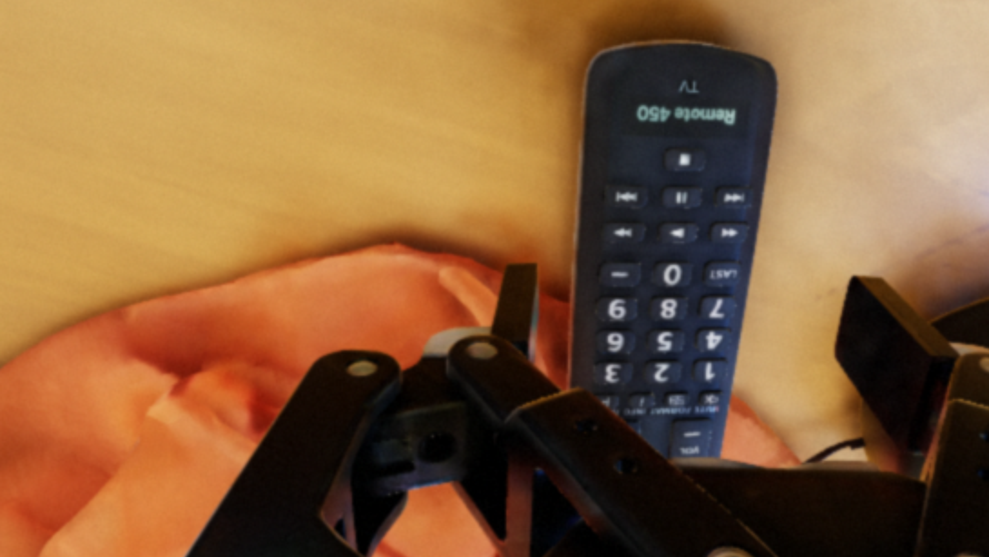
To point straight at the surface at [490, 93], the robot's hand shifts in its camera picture up.
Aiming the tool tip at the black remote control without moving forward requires 0.5 centimetres left and 0.5 centimetres up.
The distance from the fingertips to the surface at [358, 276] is 10.7 centimetres.
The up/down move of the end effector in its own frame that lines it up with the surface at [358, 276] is 1.8 centimetres down.
